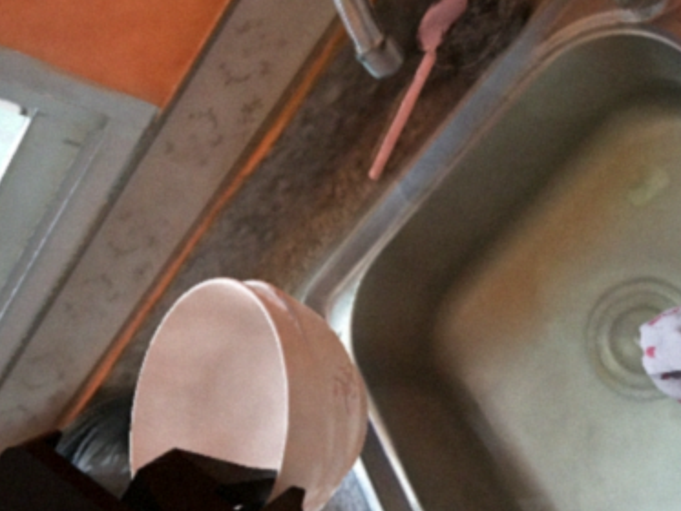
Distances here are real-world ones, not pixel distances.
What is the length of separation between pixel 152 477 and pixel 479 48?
1.513 ft

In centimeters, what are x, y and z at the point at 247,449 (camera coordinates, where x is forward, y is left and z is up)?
(31.7, 4.5, -9.4)

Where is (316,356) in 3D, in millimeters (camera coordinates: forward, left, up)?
(257, 9, -40)

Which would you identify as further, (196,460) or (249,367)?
(249,367)

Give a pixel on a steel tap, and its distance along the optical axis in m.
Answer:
(384,53), 0.346 m

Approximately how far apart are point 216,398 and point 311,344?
92 mm

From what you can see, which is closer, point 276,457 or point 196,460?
point 196,460

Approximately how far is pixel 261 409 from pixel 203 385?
0.032 metres

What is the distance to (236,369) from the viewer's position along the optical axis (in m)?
0.326

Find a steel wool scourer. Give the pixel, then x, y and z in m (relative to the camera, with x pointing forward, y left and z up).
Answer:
[459,46], at (0.538, -0.100, 0.177)

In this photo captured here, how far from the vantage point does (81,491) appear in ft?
0.516

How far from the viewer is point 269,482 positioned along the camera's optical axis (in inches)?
8.96

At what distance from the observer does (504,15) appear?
1.707 ft

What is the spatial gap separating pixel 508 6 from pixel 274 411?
396mm

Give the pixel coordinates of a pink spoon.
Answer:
(431, 24)

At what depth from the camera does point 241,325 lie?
1.032ft

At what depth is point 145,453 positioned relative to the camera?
30.8cm

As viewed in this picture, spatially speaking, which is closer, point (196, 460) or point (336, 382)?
point (196, 460)

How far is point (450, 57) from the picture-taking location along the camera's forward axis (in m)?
0.548

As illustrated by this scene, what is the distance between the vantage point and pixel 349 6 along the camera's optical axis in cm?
33.1
